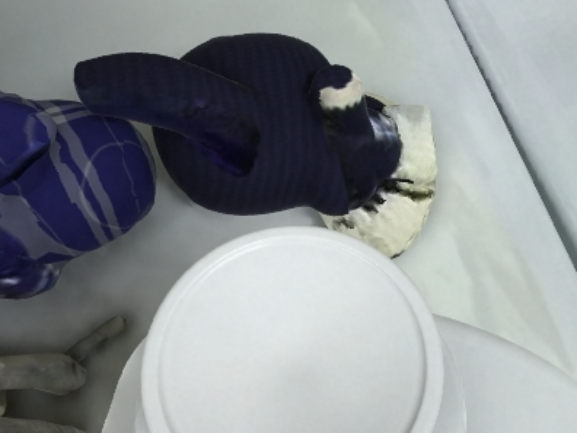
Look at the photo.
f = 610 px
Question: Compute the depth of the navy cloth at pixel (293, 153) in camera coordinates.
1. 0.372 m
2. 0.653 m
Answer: 1

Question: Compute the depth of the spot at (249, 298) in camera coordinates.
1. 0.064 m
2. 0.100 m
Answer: 2

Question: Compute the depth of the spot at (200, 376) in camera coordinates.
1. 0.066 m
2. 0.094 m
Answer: 2

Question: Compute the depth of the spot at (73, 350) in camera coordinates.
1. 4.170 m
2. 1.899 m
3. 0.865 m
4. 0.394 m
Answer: 4

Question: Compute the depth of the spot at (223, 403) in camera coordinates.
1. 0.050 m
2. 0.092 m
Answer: 2

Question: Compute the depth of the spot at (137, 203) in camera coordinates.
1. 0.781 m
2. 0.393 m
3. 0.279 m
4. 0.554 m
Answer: 2

